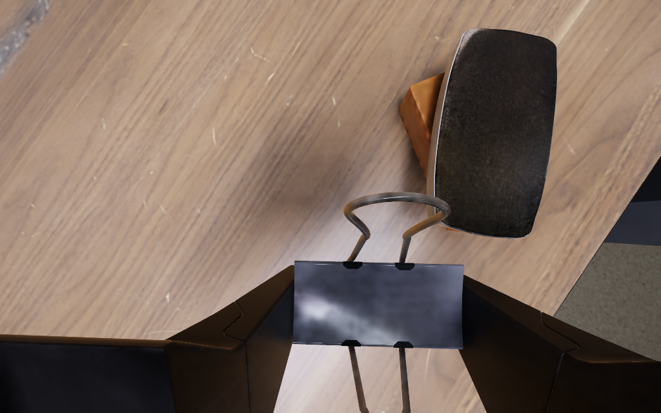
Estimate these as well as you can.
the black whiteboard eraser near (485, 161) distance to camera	16 centimetres.
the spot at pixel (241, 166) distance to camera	23 centimetres.
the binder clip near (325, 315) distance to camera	9 centimetres.
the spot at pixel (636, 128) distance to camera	22 centimetres.
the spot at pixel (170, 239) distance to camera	23 centimetres.
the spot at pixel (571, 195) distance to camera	22 centimetres.
